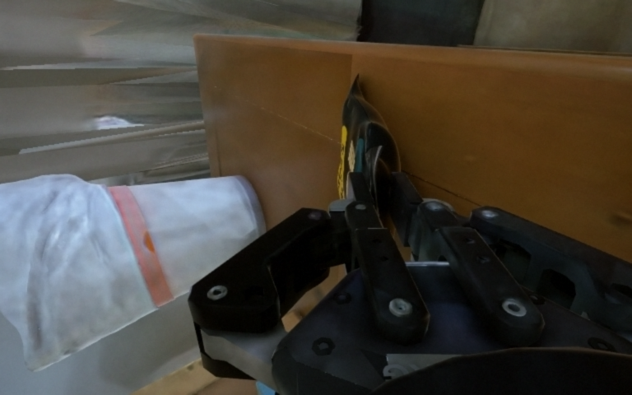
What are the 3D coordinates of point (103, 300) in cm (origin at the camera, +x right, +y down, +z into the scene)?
(-26.9, 13.0, 42.3)

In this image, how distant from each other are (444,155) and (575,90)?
0.08 metres

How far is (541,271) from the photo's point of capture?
109mm

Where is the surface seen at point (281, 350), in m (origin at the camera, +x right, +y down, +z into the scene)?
(-0.007, 0.034, 0.073)

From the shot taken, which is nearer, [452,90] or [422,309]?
[422,309]

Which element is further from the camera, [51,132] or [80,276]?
[51,132]

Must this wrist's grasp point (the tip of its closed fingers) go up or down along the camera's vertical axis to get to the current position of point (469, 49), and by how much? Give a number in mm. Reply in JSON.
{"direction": "up", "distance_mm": 86}

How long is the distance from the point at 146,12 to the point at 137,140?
1.345 ft

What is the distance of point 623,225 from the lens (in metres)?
0.15

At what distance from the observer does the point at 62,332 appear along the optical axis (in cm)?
40.6

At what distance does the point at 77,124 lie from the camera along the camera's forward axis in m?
1.02

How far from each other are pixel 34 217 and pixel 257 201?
11.22 inches

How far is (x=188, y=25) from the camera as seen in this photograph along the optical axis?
113.1 cm

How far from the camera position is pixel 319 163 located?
0.36 metres

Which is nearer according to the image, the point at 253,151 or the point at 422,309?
the point at 422,309

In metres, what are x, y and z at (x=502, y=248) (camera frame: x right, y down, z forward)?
(0.072, 0.019, 0.129)

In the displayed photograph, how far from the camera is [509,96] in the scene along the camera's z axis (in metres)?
0.18

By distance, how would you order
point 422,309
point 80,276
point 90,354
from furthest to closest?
point 90,354
point 80,276
point 422,309

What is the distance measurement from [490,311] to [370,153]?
9.5cm

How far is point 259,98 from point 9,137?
92.9cm

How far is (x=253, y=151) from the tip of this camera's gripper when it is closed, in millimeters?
382

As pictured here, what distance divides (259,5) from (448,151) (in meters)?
1.20

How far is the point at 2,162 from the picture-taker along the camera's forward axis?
99.1 cm

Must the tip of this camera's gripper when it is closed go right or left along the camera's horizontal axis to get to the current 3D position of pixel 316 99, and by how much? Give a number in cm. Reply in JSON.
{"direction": "left", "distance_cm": 3.1}

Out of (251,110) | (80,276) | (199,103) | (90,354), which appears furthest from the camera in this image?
(199,103)

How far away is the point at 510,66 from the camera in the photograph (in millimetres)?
178

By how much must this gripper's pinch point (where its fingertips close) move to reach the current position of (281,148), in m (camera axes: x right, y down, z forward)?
(-0.077, -0.060, 0.266)
